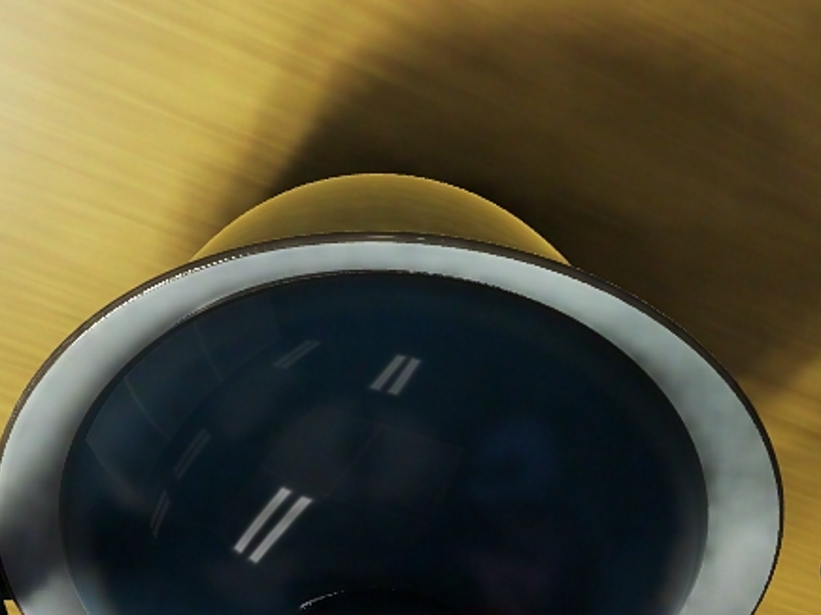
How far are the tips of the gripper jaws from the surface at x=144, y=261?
6.0 cm
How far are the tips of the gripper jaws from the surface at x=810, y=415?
8.2 cm
